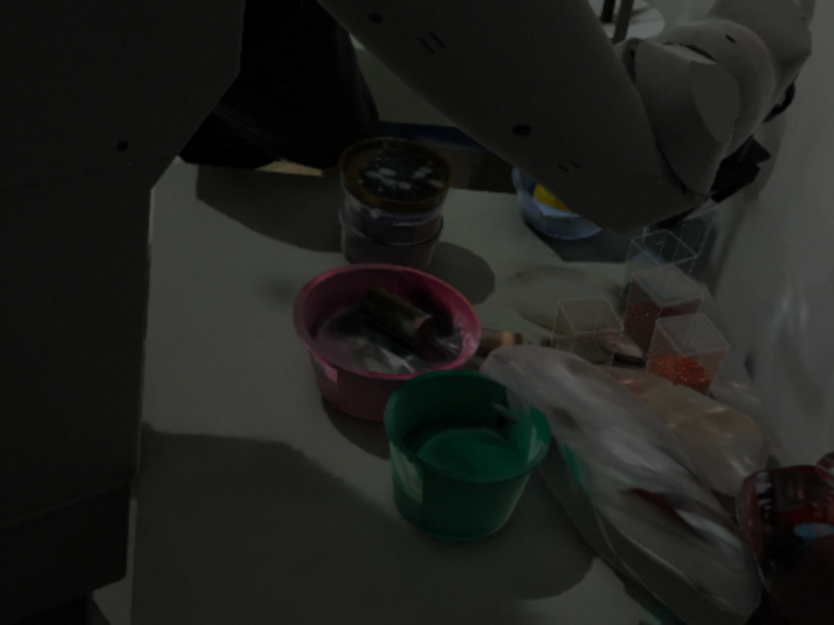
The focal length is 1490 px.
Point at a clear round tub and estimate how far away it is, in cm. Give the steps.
Pixel: (383, 226)
Edge pixels: (344, 210), (441, 216)
Size in the image = √((441 − 344)² + (216 − 210)²) = 97 px
Physical size ≈ 9.0 cm
Distance from the camera = focal length × physical size ÷ size in the image = 1490 × 9.0 ÷ 97 = 138.2 cm
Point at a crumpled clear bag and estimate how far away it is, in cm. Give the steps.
Pixel: (598, 452)
Edge pixels: (571, 519), (682, 444)
Size in the image = √((682 − 571)² + (519 − 444)²) = 134 px
Physical size ≈ 11.3 cm
Distance from the camera = focal length × physical size ÷ size in the image = 1490 × 11.3 ÷ 134 = 125.6 cm
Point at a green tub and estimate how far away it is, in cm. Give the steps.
Pixel: (435, 448)
Edge pixels: (467, 370), (467, 539)
Size in the image = 539 − 370 = 169 px
Physical size ≈ 13.6 cm
Distance from the camera = focal length × physical size ÷ size in the image = 1490 × 13.6 ÷ 169 = 119.9 cm
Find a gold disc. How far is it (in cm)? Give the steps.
Pixel: (402, 169)
Edge pixels: (339, 166), (451, 184)
Size in the image = √((451 − 339)² + (184 − 166)²) = 113 px
Physical size ≈ 10.5 cm
Distance from the camera = focal length × physical size ÷ size in the image = 1490 × 10.5 ÷ 113 = 138.5 cm
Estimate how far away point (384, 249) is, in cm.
137.1
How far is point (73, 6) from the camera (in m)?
0.871
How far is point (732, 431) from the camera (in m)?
1.274
